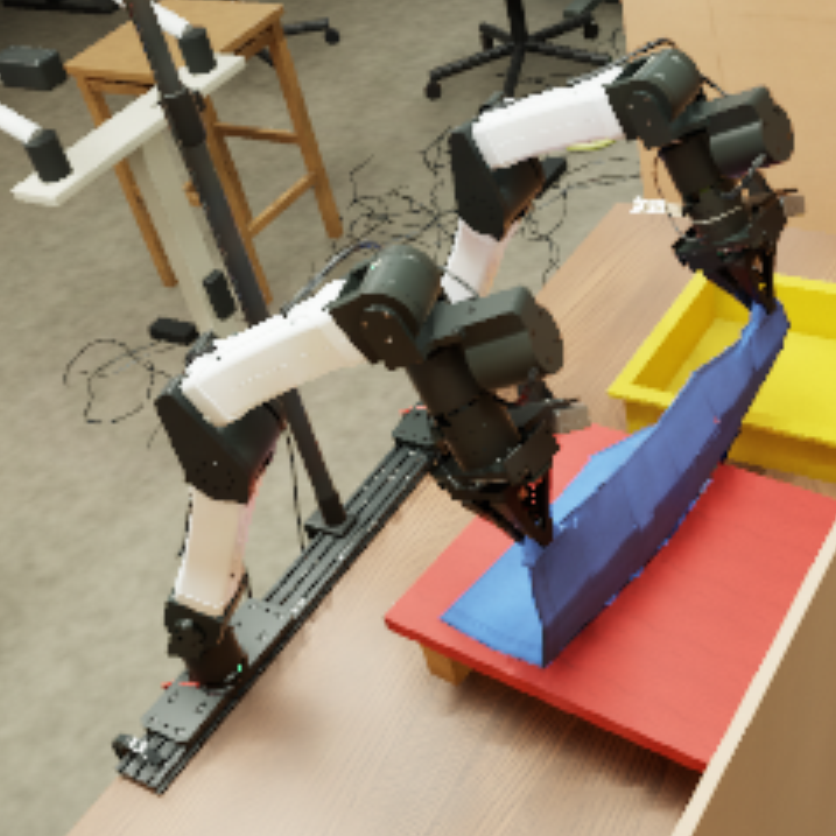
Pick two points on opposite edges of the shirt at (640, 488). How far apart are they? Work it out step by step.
True size: about 46.6 cm
Edge pixels: (490, 647), (786, 336)
Size in the image = sqrt((786 - 490)^2 + (647 - 336)^2) = 429 px
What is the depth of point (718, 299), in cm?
177.6
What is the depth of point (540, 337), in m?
0.991
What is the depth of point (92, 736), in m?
2.422
